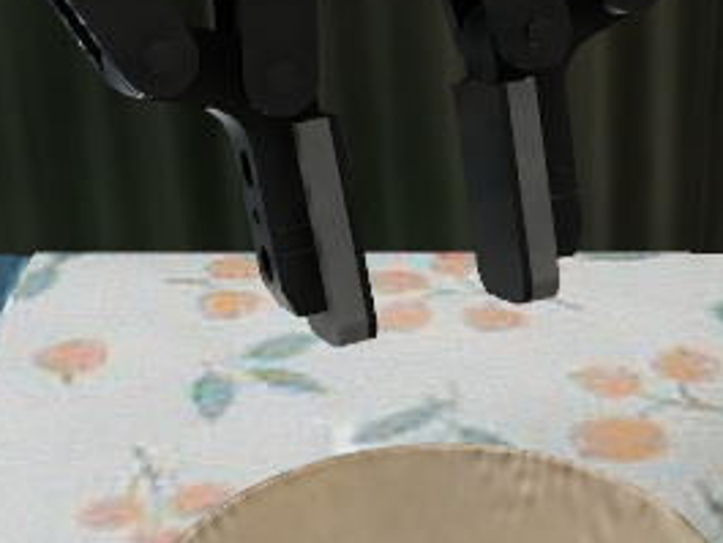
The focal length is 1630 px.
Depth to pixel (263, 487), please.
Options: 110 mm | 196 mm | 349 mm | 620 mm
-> 349 mm
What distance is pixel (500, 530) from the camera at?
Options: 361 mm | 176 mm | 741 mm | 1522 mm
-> 361 mm
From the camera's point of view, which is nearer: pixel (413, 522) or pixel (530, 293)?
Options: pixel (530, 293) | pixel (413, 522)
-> pixel (530, 293)
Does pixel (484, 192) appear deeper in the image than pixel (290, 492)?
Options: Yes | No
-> No
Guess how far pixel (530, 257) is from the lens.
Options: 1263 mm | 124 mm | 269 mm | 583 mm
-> 269 mm
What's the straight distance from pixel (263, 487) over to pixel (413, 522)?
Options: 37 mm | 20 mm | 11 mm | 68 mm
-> 37 mm
